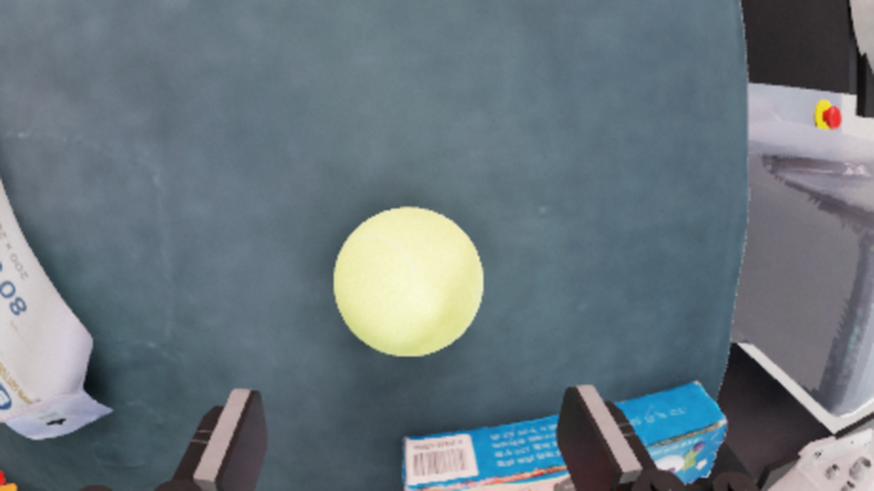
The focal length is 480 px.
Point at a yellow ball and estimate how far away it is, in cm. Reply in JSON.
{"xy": [382, 272], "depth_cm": 18.3}
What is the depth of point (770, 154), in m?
0.401
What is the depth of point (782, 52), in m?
0.282
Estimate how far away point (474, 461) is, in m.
0.251
